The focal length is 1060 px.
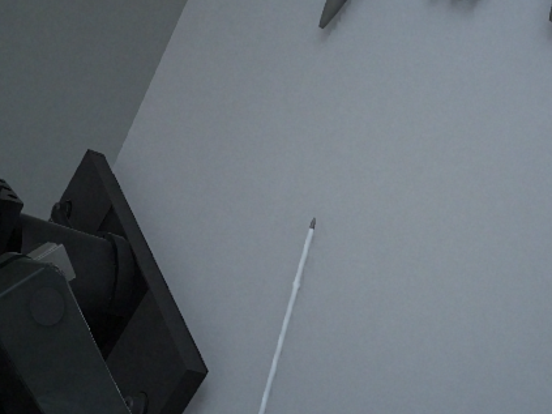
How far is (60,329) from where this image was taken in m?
0.229

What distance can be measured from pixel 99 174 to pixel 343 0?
0.196m

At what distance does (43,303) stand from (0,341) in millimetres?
12

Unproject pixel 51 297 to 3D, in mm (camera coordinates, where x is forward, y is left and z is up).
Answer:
(229, 48, -19)

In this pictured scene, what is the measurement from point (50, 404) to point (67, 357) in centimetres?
1.1

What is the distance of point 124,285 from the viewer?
1.741ft

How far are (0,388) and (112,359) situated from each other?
0.971 ft

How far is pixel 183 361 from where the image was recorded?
1.544 feet

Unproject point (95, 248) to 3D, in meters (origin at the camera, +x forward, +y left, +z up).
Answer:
(0.536, 0.090, -0.021)

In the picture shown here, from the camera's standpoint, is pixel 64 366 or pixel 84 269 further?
pixel 84 269

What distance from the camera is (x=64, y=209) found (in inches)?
24.56

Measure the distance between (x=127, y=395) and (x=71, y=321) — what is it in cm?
27.9

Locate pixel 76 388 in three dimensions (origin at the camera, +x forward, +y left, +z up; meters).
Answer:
(0.228, 0.042, -0.039)

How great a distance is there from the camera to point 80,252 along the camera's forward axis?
1.730ft

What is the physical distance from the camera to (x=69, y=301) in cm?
23.2

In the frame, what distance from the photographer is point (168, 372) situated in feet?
1.566

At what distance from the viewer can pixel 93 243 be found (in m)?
0.539

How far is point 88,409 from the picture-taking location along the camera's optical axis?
0.228 metres

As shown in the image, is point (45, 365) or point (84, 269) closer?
point (45, 365)

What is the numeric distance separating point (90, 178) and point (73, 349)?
1.285 ft
